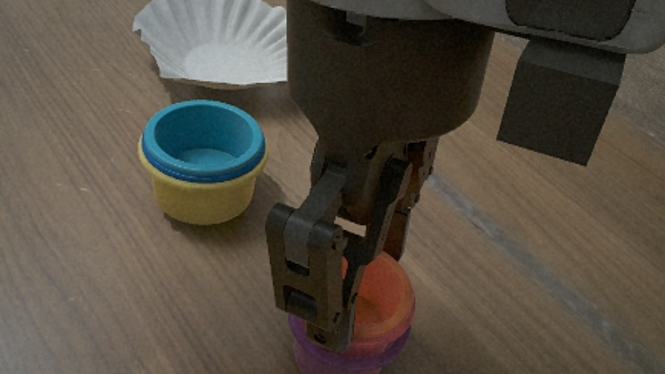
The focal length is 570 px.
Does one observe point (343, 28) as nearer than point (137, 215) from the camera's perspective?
Yes

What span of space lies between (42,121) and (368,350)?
32.0 centimetres

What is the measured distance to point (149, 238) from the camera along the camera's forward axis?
381 mm

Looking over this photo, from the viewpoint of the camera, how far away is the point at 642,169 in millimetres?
540

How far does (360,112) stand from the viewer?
0.625ft

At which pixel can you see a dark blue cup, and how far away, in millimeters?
(232,173), 366 millimeters

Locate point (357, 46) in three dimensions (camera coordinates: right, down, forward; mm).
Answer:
(8, -43, 177)

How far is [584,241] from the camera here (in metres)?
0.45

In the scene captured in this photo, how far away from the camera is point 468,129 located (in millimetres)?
540

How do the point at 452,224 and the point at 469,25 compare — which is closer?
the point at 469,25

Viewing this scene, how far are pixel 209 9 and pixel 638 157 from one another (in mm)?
447

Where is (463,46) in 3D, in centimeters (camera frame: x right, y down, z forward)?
(4.1, -4.4, 18.0)

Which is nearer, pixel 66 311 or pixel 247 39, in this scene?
pixel 66 311

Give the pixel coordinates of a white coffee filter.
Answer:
(209, 55)

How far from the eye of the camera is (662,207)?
50.0cm

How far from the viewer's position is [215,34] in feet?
1.88

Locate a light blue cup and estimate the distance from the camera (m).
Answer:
(192, 141), 0.424 m

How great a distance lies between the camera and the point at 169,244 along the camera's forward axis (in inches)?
14.96

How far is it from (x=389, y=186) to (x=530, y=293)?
22.5cm

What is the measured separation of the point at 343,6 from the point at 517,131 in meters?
0.06
